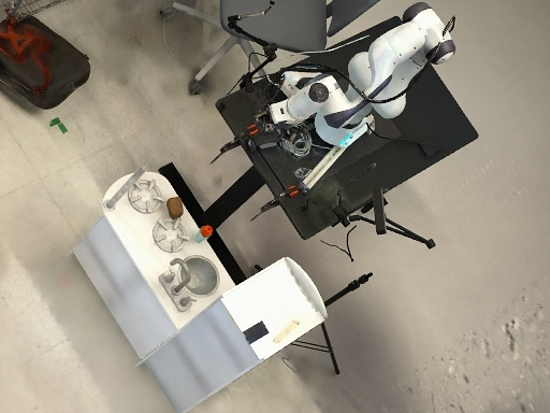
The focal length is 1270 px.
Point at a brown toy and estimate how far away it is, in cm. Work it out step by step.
Position in the image: (173, 213)
Endpoints: (173, 196), (176, 218)
Size in pixels = √((176 − 173)² + (218 − 196)²) = 22 px
Physical size ≈ 7.8 cm
Depth = focal length × physical size ÷ size in pixels = 1270 × 7.8 ÷ 22 = 450.3 cm
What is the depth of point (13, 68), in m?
4.95
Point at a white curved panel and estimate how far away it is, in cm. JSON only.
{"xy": [304, 276], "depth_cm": 431.0}
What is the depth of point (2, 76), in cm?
498.7
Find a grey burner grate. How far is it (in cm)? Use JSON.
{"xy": [147, 201], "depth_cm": 461.2}
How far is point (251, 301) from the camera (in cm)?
422.7
